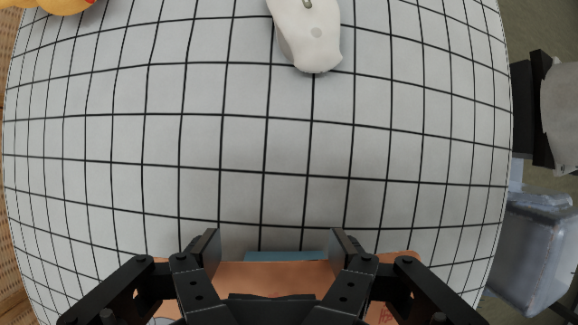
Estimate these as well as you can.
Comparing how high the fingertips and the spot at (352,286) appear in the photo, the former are higher.
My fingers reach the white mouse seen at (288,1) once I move 0.01 m to the right, 0.17 m up and 0.05 m forward.
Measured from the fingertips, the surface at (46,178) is 0.28 m away.
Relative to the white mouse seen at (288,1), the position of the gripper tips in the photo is lower.
